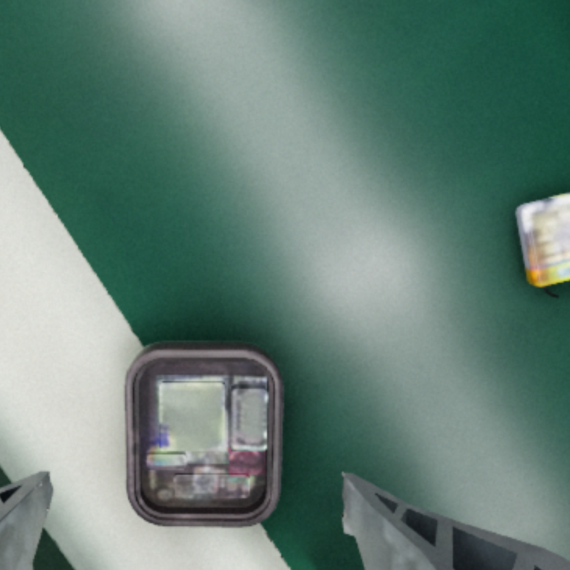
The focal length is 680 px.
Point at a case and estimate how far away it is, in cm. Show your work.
Position in the image: (222, 469)
Edge pixels: (203, 340), (203, 525)
Apparent size = 525 - 340 = 185 px
Physical size ~ 4.3 cm
Distance from the camera = focal length * physical size / apparent size = 680 * 4.3 / 185 = 15.8 cm
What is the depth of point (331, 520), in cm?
16.8
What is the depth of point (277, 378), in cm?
15.0
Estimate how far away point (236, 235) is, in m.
0.15
